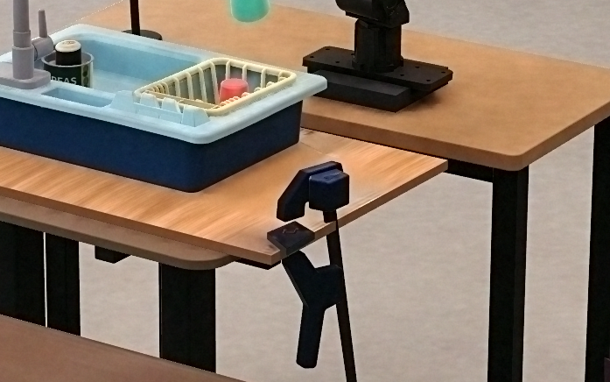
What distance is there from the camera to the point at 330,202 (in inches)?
159.97

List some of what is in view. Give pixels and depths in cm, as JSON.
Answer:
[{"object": "light blue toy sink", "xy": [18, 102], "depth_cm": 432.6}, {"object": "green cup", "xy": [246, 2], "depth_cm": 430.5}, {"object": "dark blue clamp", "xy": [306, 187], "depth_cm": 407.7}, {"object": "yellow dish rack", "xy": [248, 97], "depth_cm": 427.0}, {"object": "gray toy faucet spout", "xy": [21, 38], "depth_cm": 430.7}]

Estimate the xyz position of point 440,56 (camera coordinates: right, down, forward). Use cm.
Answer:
(18.7, -18.5, 480.9)

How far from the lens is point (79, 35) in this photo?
4530 mm

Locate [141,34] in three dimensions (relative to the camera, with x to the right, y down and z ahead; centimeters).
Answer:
(-22.9, -21.8, 486.1)

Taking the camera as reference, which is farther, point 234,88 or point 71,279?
point 71,279

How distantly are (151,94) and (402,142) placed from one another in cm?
39.1

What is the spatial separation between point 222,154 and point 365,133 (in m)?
0.357

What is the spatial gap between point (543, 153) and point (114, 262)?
0.664 metres

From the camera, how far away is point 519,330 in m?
4.585

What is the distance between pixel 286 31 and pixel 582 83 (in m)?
0.456

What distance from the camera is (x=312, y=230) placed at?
4.076 m

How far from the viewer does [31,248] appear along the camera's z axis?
442.9 centimetres

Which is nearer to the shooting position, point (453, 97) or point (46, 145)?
point (46, 145)

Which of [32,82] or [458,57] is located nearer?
[32,82]

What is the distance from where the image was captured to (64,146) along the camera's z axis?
4306 mm

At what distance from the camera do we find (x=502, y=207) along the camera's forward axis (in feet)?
14.817

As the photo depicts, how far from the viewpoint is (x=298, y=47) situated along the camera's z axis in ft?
15.886
